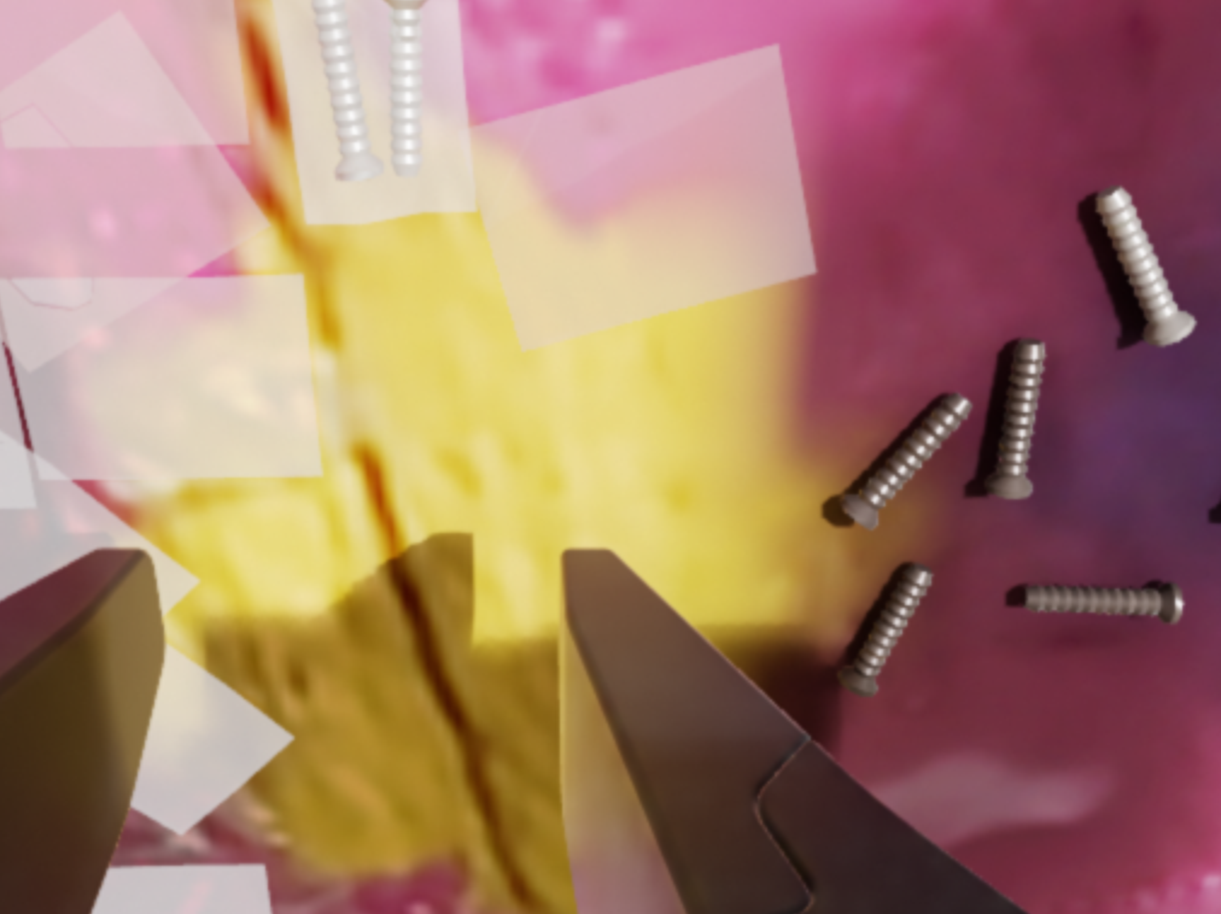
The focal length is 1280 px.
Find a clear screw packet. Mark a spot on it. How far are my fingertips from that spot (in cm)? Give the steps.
Where the fingertips would meet: at (361, 607), depth ≈ 10.6 cm
Clear screw packet: at (348, 32), depth ≈ 10.3 cm
Ahead = object depth − fingertip depth = 10.3 − 10.6 = -0.3 cm
Right of the fingertips ≈ -0.1 cm
Down from the fingertips ≈ -4.6 cm
Total distance = √(ahead² + right² + down²) = √((-0.3)² + (-0.1)² + (-4.6)²) = 4.6 cm
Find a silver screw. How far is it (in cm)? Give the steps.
Pixel: (1036, 596)
Opposite edges: (1021, 602), (1181, 602)
Span in the image = 1181 − 1021 = 160 px
Real span ≈ 1.6 cm
Depth = focal length × real span ÷ span in the image = 1280 × 1.6 ÷ 160 = 12.8 cm
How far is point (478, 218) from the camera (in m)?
0.12
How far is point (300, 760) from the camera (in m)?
0.15
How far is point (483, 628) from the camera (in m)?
0.14
